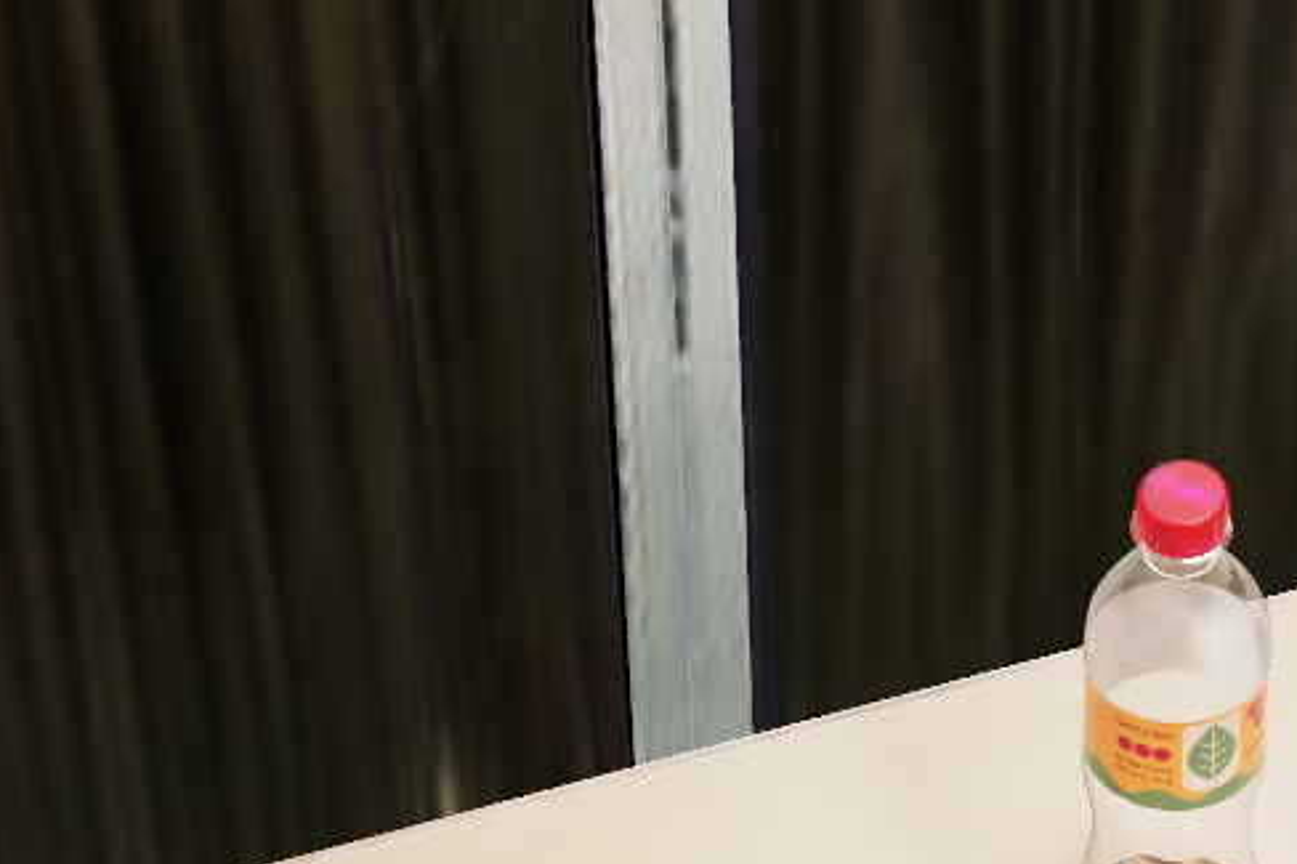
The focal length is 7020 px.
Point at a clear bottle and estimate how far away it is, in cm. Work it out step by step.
Position in the image: (1173, 713)
Opposite edges: (1082, 747), (1264, 751)
Span in the image = √((1264 - 1082)² + (751 - 747)²) = 182 px
Real span ≈ 6.1 cm
Distance = focal length × real span / span in the image = 7020 × 6.1 / 182 = 235.3 cm
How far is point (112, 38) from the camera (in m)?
2.598
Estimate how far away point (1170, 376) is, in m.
2.995
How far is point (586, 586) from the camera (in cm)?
292.3
